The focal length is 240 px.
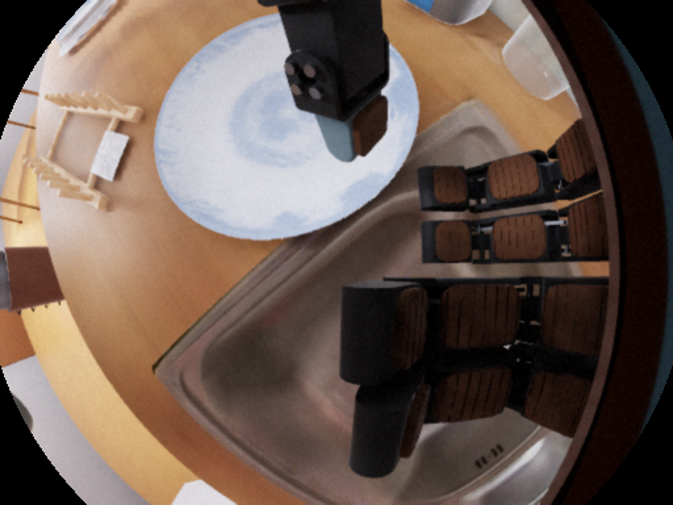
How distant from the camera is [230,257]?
0.181m

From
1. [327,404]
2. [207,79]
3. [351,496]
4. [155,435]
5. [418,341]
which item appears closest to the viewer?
[418,341]

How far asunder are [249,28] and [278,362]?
1.379 feet

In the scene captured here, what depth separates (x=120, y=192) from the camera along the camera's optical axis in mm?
180

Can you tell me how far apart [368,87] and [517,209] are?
189 mm

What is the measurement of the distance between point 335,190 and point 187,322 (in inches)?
6.70

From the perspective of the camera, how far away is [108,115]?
0.165 m

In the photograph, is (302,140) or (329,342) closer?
(302,140)

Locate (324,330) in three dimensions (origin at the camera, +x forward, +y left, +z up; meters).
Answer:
(0.362, 0.019, -0.120)

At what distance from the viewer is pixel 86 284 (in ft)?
0.604

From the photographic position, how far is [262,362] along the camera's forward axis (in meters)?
0.315

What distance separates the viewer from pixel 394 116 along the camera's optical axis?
156 millimetres

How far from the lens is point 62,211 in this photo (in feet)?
0.596

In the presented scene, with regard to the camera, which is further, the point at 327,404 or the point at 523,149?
the point at 327,404

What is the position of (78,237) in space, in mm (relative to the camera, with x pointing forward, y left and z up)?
(182, 324, 19)

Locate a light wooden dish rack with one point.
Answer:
[113,154]

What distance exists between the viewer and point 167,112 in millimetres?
148

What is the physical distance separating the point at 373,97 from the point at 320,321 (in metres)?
0.332
